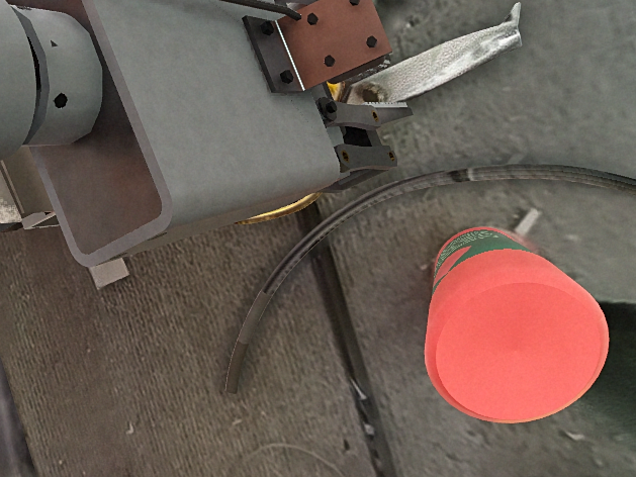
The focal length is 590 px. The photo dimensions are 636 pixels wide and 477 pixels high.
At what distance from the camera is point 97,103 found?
15.0cm

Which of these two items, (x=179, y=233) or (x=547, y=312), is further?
(x=179, y=233)

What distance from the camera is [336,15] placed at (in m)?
0.21

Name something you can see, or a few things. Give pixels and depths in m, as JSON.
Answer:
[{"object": "curved grey strip", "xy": [488, 170], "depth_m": 0.339}]

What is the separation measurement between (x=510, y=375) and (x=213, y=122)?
10.6cm

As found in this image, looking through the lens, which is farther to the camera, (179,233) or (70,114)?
(179,233)

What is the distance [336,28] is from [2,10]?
11.3 cm

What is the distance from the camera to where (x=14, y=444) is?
123.9cm

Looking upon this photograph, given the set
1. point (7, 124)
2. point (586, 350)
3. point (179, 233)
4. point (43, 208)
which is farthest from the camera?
point (43, 208)

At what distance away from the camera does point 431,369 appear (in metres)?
0.16

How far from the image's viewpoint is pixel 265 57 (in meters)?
0.20

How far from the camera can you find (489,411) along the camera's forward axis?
15.5 cm

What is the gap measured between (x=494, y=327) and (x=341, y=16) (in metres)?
0.12

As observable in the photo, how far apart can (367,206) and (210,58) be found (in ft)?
0.64

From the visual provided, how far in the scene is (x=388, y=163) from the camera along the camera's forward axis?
27.0 centimetres

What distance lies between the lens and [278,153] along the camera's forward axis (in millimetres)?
192

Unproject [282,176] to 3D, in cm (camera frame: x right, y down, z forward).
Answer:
(-1.1, -2.0, 18.9)

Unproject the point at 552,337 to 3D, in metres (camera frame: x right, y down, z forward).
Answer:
(0.060, 0.025, 0.152)
